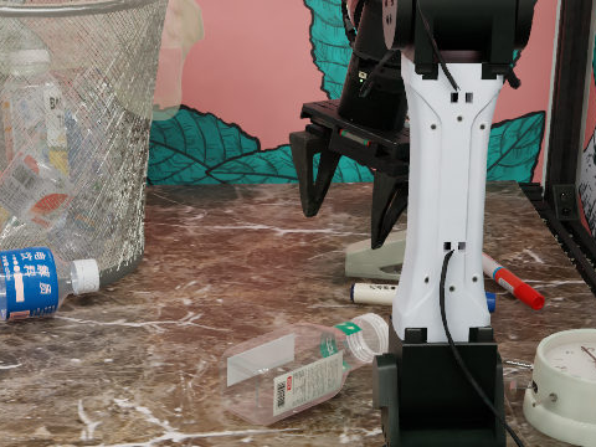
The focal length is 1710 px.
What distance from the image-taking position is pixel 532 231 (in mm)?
1807

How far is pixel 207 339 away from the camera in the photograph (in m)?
1.532

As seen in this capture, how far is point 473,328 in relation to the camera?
1.175 m

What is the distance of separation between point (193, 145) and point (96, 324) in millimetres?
436

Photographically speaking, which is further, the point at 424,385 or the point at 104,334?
the point at 104,334

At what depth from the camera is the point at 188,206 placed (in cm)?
184.8

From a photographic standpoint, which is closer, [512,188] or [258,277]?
[258,277]

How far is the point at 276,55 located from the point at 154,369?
0.560 metres

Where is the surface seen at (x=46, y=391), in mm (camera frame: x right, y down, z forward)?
(-210, 140, 1426)

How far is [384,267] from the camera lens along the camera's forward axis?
168.6cm

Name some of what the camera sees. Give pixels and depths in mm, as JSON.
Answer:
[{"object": "clear plastic bottle", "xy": [4, 287], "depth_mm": 1521}, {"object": "clear plastic container", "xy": [301, 356], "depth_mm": 1380}, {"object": "bin", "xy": [122, 267], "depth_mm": 1651}]

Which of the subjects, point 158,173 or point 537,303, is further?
point 158,173

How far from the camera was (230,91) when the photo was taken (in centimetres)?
193.2

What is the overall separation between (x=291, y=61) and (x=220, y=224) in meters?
0.234

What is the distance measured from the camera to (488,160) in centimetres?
199.1

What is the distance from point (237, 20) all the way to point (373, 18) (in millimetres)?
543

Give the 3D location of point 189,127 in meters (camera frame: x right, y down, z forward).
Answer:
(-0.123, -0.109, 1.939)

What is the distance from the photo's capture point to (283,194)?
1893mm
